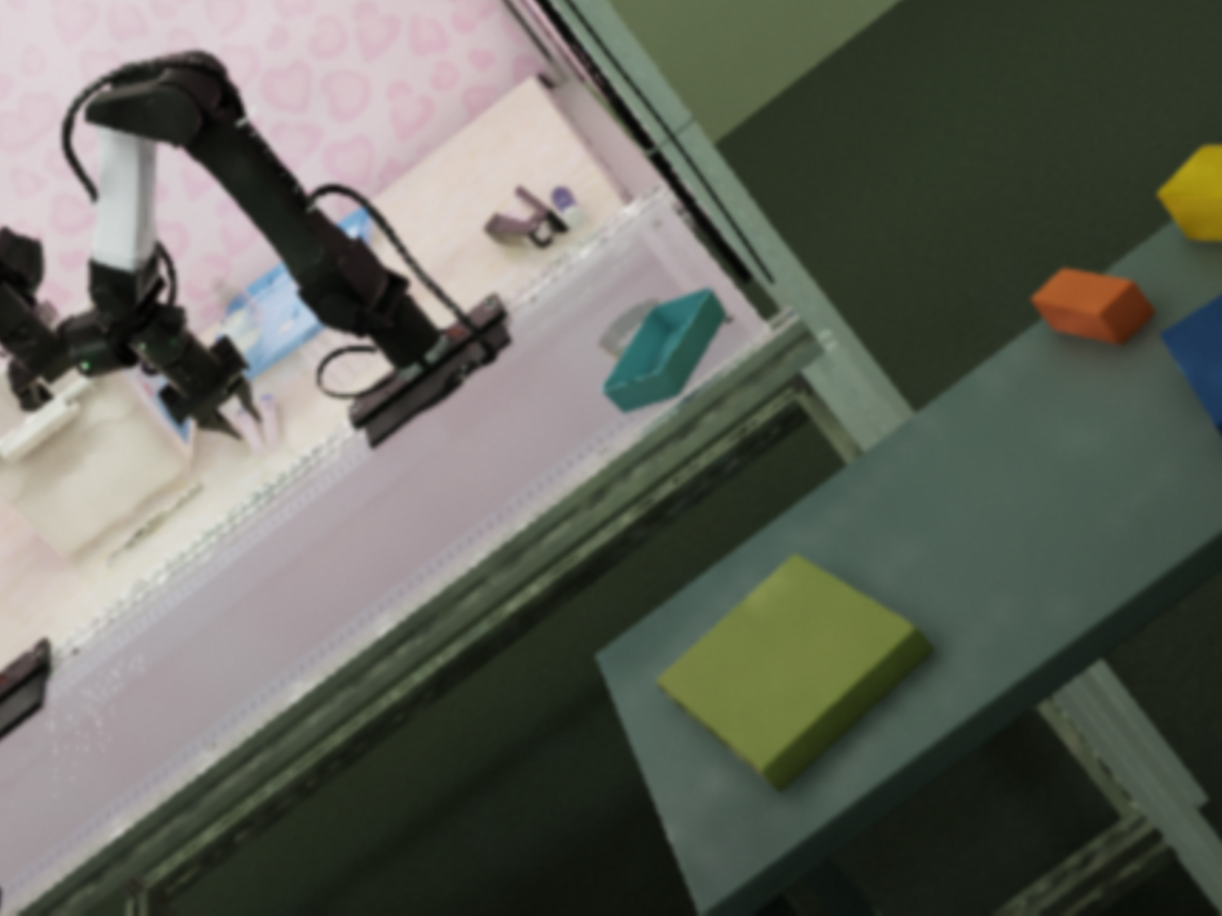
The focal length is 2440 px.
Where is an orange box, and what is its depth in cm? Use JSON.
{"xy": [1118, 304], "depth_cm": 187.8}
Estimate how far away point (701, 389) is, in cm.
205.3
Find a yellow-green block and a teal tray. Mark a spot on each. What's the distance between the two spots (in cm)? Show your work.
Yellow-green block: at (747, 662), depth ≈ 182.1 cm
Teal tray: at (662, 344), depth ≈ 216.8 cm
Difference in the image plane ≈ 22.3 cm
Depth difference = 216.8 - 182.1 = 34.7 cm
Straight-line distance = √(difference in the image plane² + depth difference²) = √(22.3² + 34.7²) = 41.2 cm
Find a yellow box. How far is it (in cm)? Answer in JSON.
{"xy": [1220, 180], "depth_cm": 188.4}
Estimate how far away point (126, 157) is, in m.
2.496
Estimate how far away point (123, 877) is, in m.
2.117
